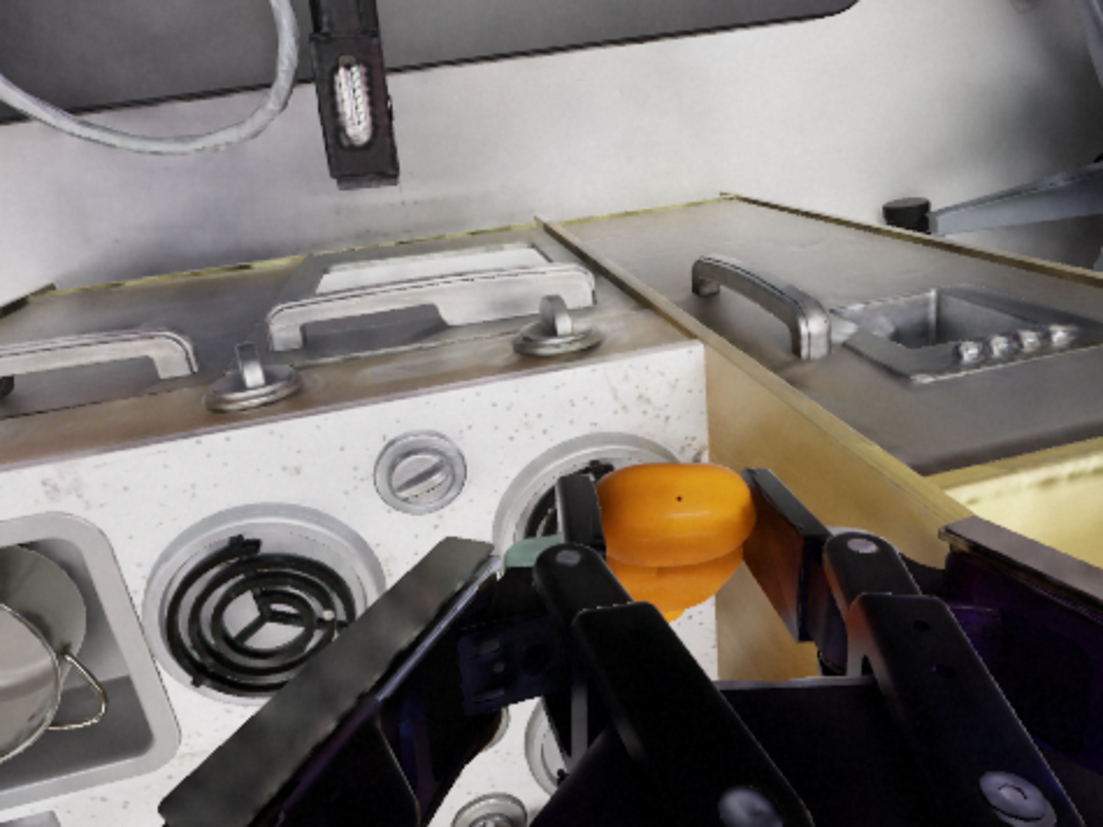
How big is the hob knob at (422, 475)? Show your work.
Physical size ≈ 3.2 cm
Edges: (399, 499), (440, 458)
Size in pixels = √((440 − 399)² + (499 − 458)²) = 58 px
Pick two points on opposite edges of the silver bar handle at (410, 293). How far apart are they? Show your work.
Physical size ≈ 24.0 cm
Edges: (260, 319), (584, 264)
Size in pixels = √((584 − 260)² + (319 − 264)²) = 329 px
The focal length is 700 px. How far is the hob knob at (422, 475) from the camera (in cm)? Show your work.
Distance = focal length × physical size ÷ size in pixels = 700 × 3.2 ÷ 58 = 38.6 cm
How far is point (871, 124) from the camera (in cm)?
101.0
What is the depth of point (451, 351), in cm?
47.1
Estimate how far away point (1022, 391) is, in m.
0.33
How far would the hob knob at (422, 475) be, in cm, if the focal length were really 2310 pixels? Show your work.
Distance = focal length × physical size ÷ size in pixels = 2310 × 3.2 ÷ 58 = 127.4 cm
